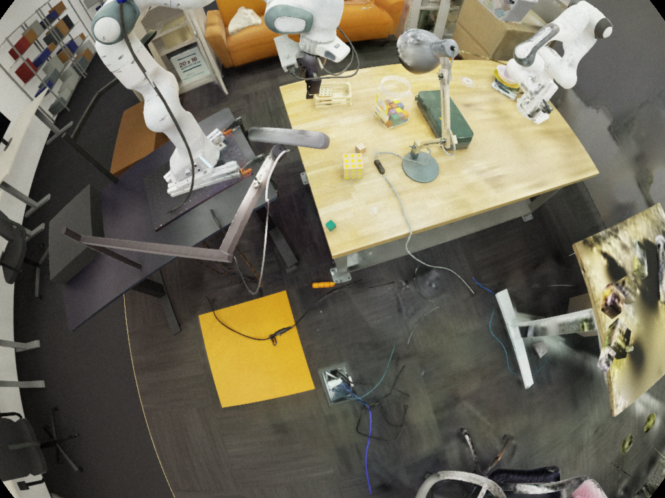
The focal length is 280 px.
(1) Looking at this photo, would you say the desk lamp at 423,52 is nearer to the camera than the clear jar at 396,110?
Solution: Yes
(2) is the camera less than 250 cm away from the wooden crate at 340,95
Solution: Yes
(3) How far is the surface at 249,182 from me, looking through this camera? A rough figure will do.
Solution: 98 cm
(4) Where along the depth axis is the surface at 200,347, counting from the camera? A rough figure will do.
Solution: 152 cm
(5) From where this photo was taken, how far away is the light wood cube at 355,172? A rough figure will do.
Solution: 95 cm
